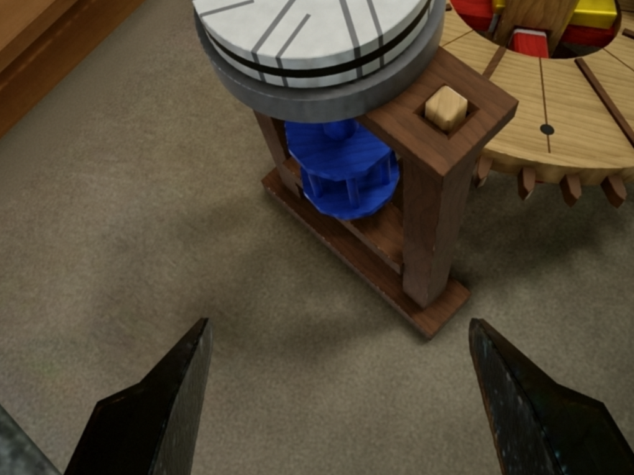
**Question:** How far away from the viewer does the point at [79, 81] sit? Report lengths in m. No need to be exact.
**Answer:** about 0.48m

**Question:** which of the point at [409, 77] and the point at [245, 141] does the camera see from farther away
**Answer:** the point at [245, 141]

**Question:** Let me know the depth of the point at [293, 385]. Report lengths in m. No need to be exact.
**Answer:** about 0.38m

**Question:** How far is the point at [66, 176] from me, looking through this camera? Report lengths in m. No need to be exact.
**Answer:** about 0.45m

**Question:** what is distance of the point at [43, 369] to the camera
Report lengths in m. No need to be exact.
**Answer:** about 0.40m

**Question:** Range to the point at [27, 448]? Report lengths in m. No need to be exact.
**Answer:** about 0.40m

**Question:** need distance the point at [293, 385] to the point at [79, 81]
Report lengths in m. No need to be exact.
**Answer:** about 0.30m

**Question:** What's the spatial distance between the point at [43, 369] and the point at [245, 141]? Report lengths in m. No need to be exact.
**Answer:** about 0.21m

